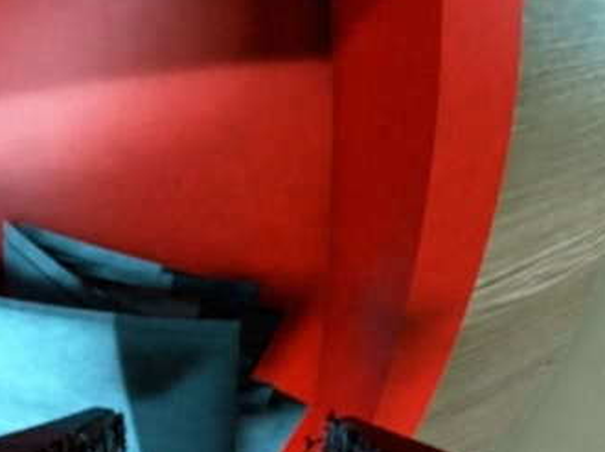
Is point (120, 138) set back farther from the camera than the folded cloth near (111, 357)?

yes

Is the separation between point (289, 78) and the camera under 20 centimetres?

yes

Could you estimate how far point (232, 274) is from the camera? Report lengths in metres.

around 0.157 metres

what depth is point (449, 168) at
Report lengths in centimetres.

around 8.4 centimetres

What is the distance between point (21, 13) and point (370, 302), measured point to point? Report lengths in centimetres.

around 13.6 centimetres

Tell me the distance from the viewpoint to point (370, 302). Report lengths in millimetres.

around 127 millimetres

